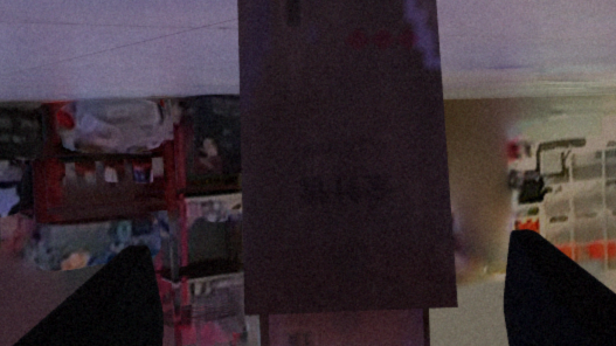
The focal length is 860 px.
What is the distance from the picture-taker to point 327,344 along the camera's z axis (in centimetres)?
17.2

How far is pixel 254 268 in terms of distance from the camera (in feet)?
0.42

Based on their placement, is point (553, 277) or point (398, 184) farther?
point (398, 184)

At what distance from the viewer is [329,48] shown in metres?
0.14

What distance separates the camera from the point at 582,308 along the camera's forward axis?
85 mm

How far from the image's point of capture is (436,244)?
0.426 feet

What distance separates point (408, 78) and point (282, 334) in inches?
2.51

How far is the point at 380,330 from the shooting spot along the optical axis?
0.564ft

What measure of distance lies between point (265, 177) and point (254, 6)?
28mm

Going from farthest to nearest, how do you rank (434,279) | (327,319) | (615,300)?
1. (327,319)
2. (434,279)
3. (615,300)

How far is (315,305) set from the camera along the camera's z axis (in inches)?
5.06

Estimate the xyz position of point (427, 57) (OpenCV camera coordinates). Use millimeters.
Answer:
(19, -18, 135)

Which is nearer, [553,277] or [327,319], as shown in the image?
[553,277]

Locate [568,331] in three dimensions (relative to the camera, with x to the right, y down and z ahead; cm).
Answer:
(2.6, 1.6, 8.6)

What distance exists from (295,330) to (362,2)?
0.07 meters

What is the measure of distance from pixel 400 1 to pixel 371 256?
0.133 feet

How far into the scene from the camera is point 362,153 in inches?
5.21
